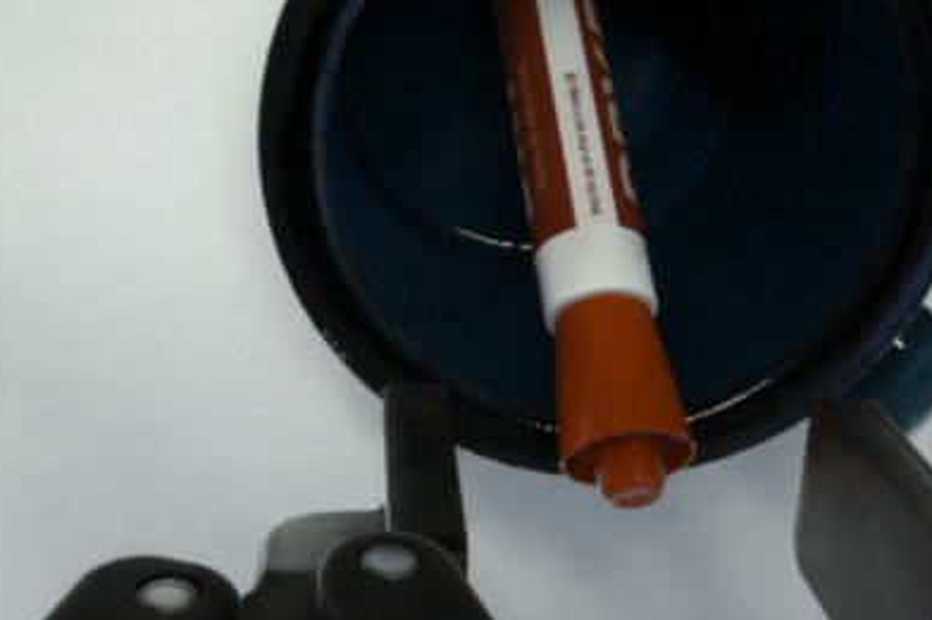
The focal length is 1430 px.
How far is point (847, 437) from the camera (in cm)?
15.4
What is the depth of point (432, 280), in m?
0.25
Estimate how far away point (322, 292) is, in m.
0.21
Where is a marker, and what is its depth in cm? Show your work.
Location: (578, 87)
Endpoints: (510, 101), (612, 84)
Size in the image = √((612 − 510)² + (101 − 84)²) = 103 px
Actual size ≈ 1.7 cm
Distance = focal length × actual size / size in the image = 1430 × 1.7 / 103 = 23.6 cm
